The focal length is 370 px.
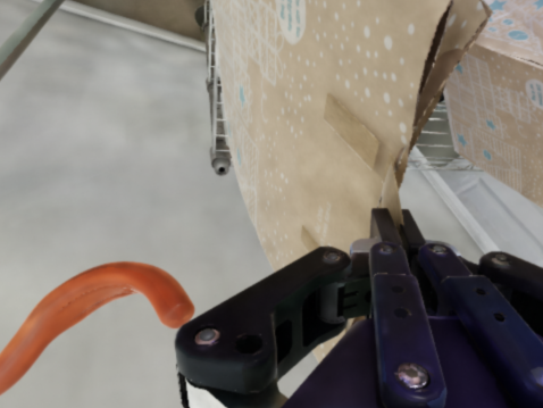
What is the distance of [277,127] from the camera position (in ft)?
0.983

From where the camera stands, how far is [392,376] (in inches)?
2.64

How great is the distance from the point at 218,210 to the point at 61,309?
0.581 m

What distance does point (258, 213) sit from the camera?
0.400 meters

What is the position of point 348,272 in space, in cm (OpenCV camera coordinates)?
(2.5, 2.1, 11.4)

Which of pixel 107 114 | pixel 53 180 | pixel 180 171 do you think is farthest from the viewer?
pixel 107 114

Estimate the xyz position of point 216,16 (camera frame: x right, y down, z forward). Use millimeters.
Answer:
(-58, -206, 413)

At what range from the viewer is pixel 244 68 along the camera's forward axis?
1.131ft

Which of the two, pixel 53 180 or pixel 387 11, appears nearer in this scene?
pixel 387 11

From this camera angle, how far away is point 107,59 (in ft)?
3.723

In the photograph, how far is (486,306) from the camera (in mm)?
84

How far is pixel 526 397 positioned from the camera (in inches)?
2.46

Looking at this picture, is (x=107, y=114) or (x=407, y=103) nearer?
(x=407, y=103)

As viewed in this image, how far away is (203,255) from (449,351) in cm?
62.6

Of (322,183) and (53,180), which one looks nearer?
(322,183)

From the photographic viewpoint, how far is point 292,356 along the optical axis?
0.108 m

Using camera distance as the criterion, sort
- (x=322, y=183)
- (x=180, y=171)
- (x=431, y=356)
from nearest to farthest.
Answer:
(x=431, y=356) < (x=322, y=183) < (x=180, y=171)

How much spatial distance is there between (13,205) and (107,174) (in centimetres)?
16.0

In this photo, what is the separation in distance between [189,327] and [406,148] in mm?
121

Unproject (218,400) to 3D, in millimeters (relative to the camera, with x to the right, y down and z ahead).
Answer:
(-10, 41, 82)

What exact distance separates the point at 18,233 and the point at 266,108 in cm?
49.2

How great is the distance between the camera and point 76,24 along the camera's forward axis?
4.095 ft

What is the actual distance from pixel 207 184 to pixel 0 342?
440 millimetres
